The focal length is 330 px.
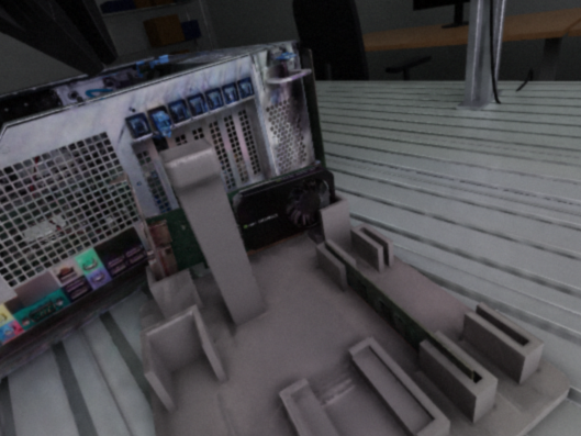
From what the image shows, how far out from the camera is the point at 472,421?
7.06 inches

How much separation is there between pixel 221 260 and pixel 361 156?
1.057 feet

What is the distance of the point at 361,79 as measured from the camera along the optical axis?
5.324 ft

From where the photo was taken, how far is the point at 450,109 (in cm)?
57.8

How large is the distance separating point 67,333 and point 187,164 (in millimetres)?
213

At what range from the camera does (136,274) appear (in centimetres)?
31.1

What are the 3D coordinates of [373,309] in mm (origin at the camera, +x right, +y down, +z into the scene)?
(58, 62, 246)

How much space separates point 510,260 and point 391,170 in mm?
190

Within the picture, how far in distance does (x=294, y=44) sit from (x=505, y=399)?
1.214 ft

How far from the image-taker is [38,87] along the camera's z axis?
52.8cm

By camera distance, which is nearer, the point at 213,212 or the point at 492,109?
the point at 213,212

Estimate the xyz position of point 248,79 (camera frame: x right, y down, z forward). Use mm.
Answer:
(-46, -152, 343)

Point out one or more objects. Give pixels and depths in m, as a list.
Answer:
- green ram stick [366, 292]: 0.243 m

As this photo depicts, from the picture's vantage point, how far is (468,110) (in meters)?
0.559

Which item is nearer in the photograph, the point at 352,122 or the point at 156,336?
the point at 156,336

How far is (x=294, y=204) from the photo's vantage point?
0.290 m

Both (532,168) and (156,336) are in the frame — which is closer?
(156,336)

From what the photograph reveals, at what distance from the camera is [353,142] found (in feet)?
1.750
